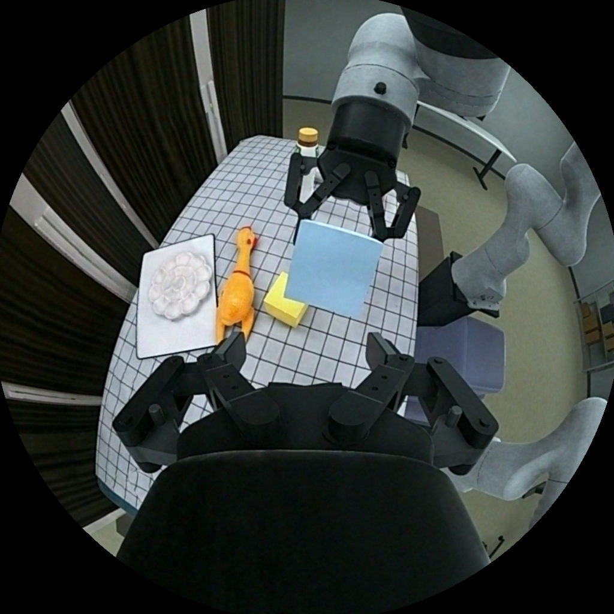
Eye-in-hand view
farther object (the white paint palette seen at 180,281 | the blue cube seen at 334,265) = white paint palette
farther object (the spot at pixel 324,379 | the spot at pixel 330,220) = spot at pixel 330,220
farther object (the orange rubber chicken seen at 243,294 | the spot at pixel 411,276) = spot at pixel 411,276
